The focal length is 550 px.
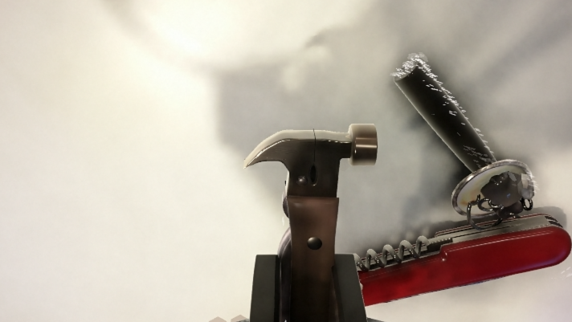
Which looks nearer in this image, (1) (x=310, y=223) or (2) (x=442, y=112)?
(1) (x=310, y=223)

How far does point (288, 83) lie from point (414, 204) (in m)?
0.071

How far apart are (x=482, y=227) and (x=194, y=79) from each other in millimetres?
125

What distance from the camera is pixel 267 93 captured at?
0.202 metres

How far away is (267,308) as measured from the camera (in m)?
0.130

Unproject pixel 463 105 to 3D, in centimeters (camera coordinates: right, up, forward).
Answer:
(6.5, 2.0, 20.4)

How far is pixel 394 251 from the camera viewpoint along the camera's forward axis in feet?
0.706

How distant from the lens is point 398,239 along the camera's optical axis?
0.228 metres

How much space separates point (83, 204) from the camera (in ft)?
0.728

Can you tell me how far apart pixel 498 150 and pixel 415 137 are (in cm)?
3.2

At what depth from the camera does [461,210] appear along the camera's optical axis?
0.215 metres

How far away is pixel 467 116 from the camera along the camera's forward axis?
20.5cm

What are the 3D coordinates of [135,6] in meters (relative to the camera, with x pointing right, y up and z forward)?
(-0.052, 0.053, 0.190)

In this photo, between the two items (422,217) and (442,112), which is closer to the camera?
(442,112)

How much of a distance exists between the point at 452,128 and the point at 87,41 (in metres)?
0.133

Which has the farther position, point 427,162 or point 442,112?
point 427,162

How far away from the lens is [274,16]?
191 millimetres
